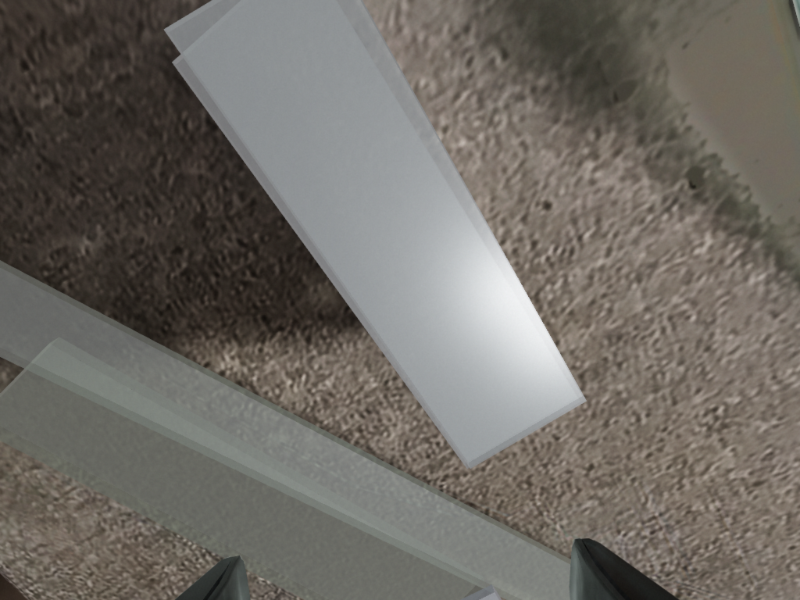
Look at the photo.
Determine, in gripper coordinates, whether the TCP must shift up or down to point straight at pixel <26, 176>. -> up
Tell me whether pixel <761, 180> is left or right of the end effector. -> right
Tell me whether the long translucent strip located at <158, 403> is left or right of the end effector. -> left
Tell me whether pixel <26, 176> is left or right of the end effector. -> left
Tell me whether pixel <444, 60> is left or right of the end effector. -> right
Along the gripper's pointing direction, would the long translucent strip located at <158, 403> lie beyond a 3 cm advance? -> Yes.
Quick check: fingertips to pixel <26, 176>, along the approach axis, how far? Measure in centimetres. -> 7.5
